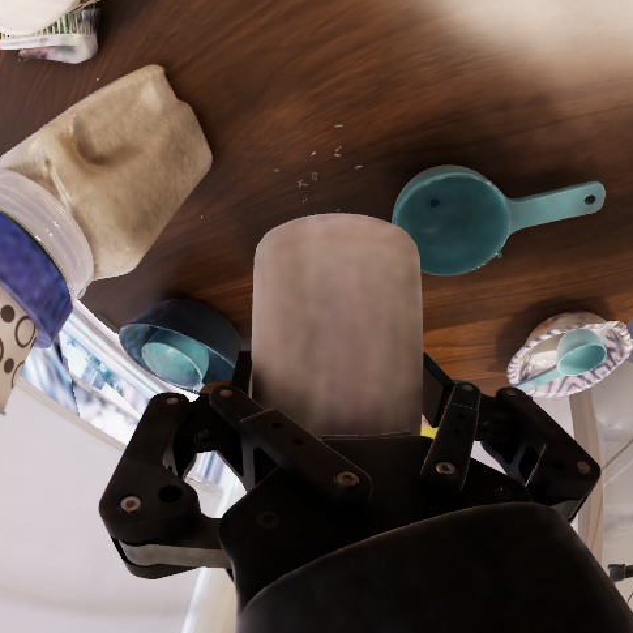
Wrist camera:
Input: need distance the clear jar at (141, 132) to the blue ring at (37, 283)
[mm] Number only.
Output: 113
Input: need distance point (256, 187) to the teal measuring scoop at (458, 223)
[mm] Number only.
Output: 158
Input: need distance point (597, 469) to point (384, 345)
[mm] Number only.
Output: 87
